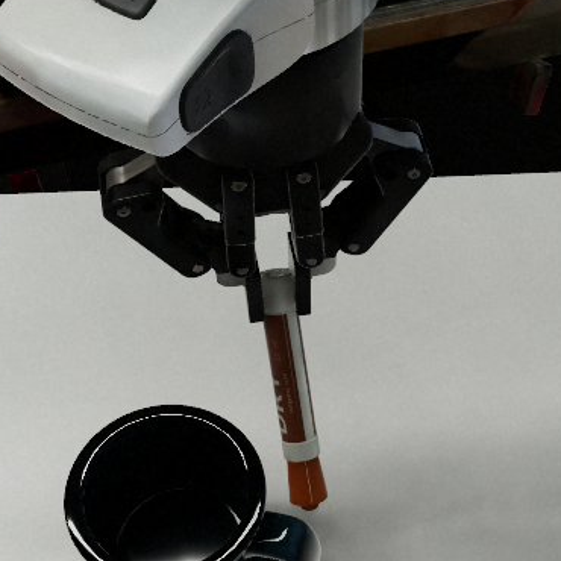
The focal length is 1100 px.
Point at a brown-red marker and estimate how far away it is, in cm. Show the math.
Pixel: (278, 323)
Edge pixels: (273, 268), (303, 460)
Apparent size = sqrt((303 - 273)**2 + (460 - 268)**2) = 194 px
True size ~ 9.3 cm
Depth = focal length * true size / apparent size = 1100 * 9.3 / 194 = 52.7 cm
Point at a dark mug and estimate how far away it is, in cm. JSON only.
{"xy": [194, 534], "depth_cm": 64.6}
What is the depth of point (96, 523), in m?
0.601
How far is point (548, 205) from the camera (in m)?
0.805
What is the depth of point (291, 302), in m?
0.506
